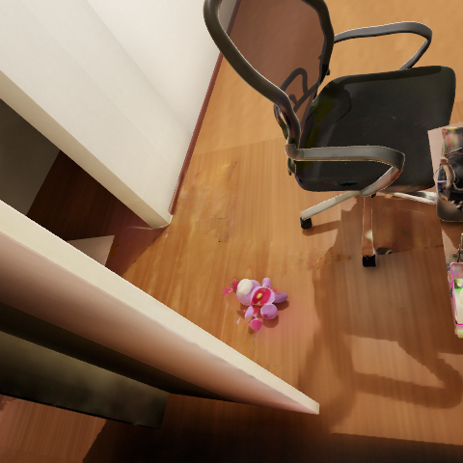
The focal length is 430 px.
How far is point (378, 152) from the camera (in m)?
1.098
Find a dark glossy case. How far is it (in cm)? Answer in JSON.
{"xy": [460, 182], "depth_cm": 75.4}
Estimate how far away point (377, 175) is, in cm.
123.0
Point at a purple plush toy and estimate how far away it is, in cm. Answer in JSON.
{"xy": [246, 295], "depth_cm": 167.9}
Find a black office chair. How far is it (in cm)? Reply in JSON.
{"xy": [364, 130], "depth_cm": 132.9}
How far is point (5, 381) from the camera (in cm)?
109.7
